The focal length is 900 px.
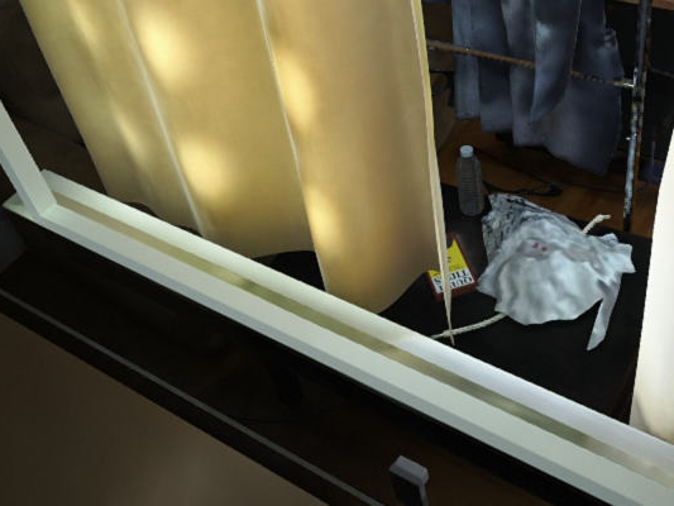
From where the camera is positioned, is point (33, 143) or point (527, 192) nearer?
point (33, 143)

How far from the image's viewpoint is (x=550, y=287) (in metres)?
1.989

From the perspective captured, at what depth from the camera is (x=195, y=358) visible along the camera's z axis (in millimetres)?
2713

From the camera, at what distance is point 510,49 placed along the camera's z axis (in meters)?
1.989

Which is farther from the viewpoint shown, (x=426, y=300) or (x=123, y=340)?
(x=123, y=340)

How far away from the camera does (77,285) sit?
9.928 feet

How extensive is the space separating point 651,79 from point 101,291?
6.217 ft

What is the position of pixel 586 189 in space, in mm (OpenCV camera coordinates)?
(802, -205, 2901)

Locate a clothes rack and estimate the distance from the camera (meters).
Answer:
(627, 225), 2.148 meters

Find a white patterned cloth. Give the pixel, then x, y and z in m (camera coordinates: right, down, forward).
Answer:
(531, 272), at (0.436, 0.044, 2.018)

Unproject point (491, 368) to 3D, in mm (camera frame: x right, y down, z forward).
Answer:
(263, 197, 1538)

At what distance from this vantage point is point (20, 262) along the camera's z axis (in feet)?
10.361

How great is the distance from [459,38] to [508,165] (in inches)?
39.32

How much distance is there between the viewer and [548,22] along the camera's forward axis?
5.517 ft

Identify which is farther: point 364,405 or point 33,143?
point 33,143

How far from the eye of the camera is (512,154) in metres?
3.075

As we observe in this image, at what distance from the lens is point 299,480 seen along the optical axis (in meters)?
2.365

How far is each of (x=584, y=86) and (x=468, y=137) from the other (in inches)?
48.76

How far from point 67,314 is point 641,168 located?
1.874 metres

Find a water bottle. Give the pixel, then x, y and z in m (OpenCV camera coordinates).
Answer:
(472, 205), at (0.336, -0.118, 2.238)
